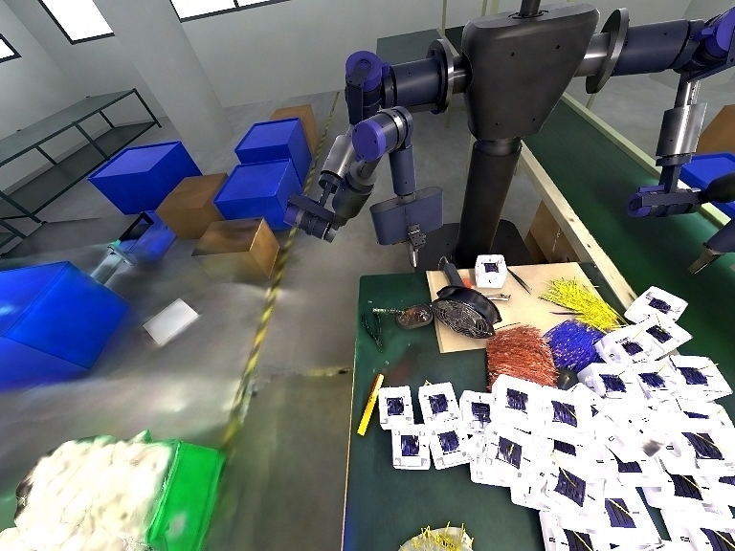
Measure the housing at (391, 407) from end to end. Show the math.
Actual size: about 7.5 cm
Endpoints: (379, 408), (411, 406)
Size in pixels = sqrt((411 - 379)^2 + (408 - 406)^2) = 32 px
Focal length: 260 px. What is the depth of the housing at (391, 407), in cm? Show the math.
Depth = focal length * actual size / size in pixels = 260 * 7.5 / 32 = 60.9 cm
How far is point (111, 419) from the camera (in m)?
1.505
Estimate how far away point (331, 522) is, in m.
1.098
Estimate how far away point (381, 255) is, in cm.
202.7
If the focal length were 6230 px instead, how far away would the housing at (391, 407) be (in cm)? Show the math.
Depth = focal length * actual size / size in pixels = 6230 * 7.5 / 32 = 1460.2 cm
